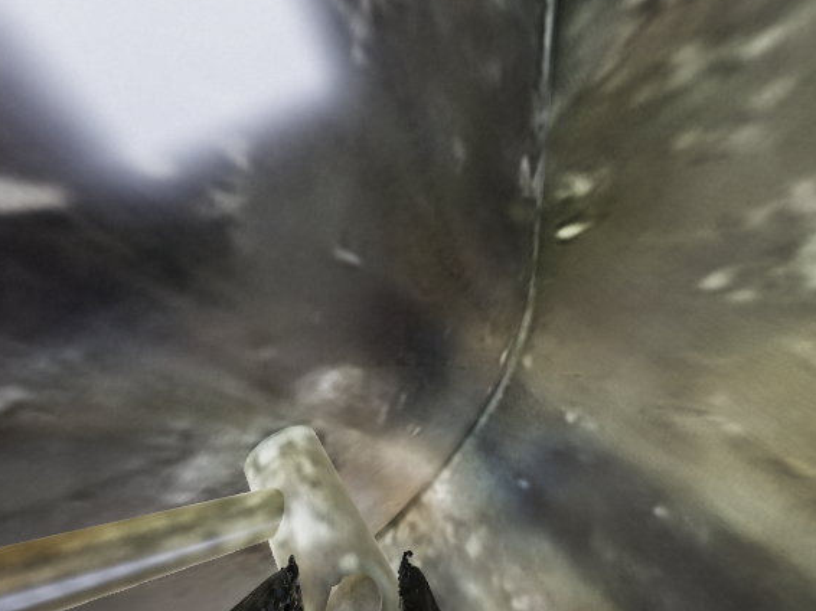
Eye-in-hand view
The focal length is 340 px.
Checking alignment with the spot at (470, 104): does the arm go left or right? Going by the photo, right.
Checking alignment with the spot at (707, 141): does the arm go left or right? Going by the photo, right.
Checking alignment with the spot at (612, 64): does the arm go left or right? Going by the photo, right.
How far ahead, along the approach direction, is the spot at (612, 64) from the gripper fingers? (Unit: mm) Estimated 41 mm.
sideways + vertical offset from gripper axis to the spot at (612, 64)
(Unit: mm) Shift 90 mm to the right and 161 mm up.
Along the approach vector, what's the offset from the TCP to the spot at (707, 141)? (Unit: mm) 31 mm ahead.
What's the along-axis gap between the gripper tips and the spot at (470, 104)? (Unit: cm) The spot at (470, 104) is 4.2 cm ahead.
